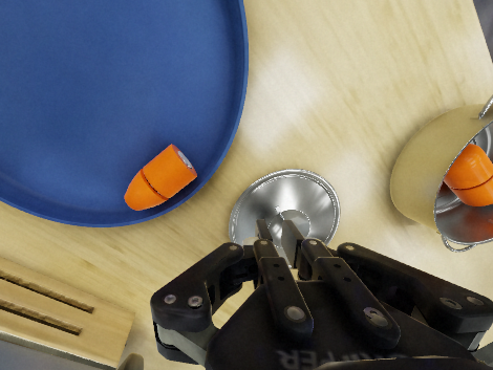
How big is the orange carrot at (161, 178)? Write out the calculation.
Actual size ≈ 6.2 cm
Edges: (128, 205), (186, 158)
Size in pixels = √((186 − 128)² + (205 − 158)²) = 75 px
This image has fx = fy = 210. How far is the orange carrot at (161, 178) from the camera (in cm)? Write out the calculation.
Depth = focal length × actual size / size in pixels = 210 × 6.2 / 75 = 17.4 cm
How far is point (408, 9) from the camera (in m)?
0.16
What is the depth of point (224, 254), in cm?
11.3
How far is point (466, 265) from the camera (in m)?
0.28
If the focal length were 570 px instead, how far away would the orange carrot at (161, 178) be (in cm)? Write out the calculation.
Depth = focal length × actual size / size in pixels = 570 × 6.2 / 75 = 47.1 cm
